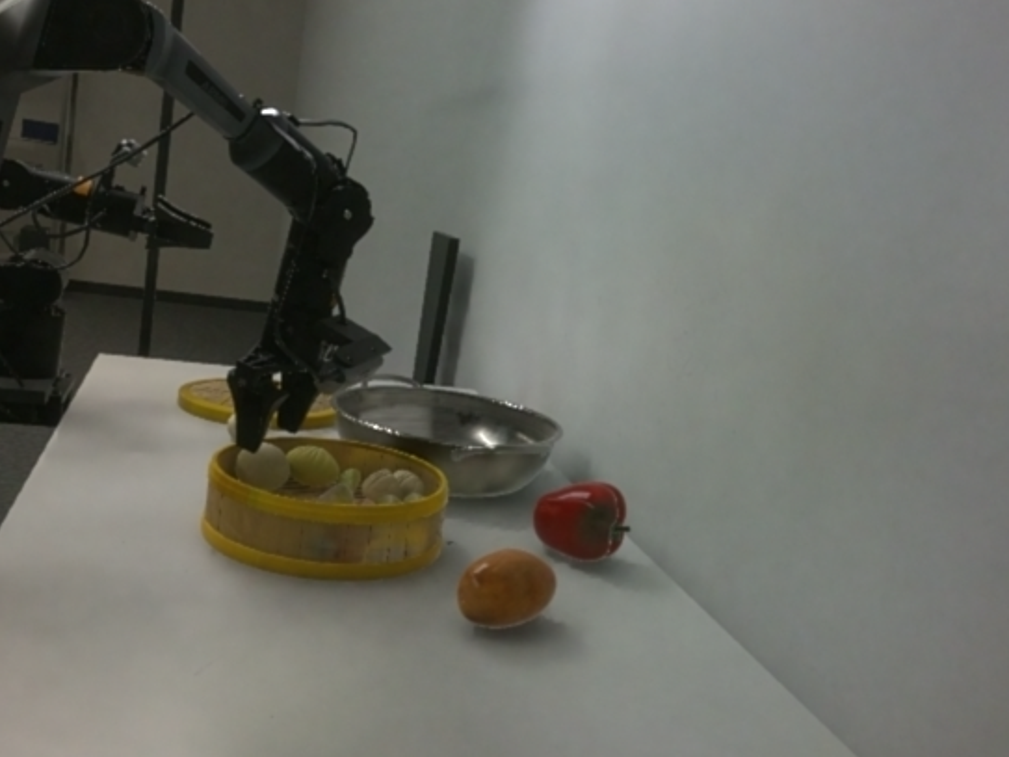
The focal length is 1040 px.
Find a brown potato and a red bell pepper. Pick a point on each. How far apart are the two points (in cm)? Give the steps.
Brown potato: at (508, 571), depth ~ 81.1 cm
Red bell pepper: at (593, 534), depth ~ 98.4 cm
Difference across the image ~ 7.8 cm
Depth difference = 98.4 - 81.1 = 17.3 cm
Total distance = sqrt(difference across the image**2 + depth difference**2) = sqrt(7.8**2 + 17.3**2) = 19.0 cm
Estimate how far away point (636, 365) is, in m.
1.16
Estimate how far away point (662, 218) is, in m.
1.13
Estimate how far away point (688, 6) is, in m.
1.12
